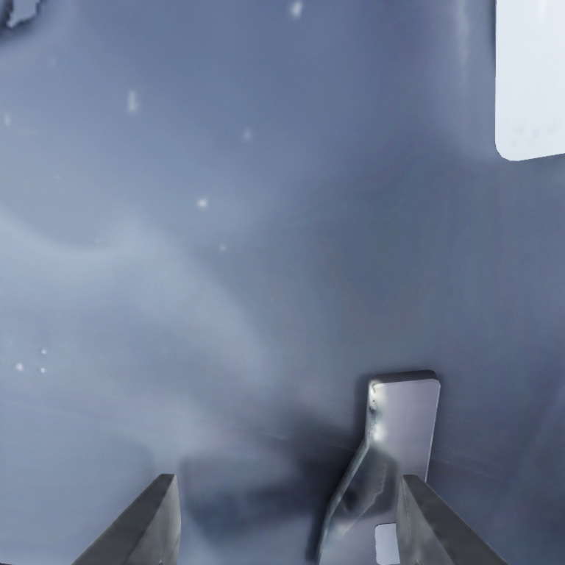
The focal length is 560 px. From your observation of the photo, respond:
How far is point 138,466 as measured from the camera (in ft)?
0.366

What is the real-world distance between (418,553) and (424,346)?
1.33 inches

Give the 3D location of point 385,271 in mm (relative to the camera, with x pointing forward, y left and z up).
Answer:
(94, -17, 2)

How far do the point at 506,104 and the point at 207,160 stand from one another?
0.045 metres

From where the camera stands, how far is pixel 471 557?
0.074m

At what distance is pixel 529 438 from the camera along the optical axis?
108 mm

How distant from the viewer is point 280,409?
106 mm

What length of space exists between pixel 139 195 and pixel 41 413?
48mm

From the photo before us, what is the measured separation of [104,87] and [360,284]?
0.050 metres

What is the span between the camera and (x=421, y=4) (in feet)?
0.252

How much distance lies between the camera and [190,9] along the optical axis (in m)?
0.077

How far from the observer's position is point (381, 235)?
0.298 feet

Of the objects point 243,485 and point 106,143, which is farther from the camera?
point 243,485

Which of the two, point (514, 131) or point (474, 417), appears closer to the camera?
point (514, 131)

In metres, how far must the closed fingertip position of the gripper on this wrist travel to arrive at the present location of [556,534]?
0.054

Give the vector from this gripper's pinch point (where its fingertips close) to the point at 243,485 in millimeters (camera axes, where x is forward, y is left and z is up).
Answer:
(7, 9, 0)

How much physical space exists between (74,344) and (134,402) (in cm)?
1.6

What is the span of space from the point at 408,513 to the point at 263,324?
4.1 centimetres

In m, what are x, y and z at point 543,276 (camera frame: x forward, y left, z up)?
(0.094, -0.044, 0.001)

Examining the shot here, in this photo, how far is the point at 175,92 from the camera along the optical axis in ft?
0.268

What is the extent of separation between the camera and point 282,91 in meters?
0.082

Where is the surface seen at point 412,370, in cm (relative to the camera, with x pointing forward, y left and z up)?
(10.2, -2.4, -1.6)

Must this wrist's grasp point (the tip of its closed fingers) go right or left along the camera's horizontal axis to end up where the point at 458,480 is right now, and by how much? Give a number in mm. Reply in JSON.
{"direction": "right", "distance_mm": 34}
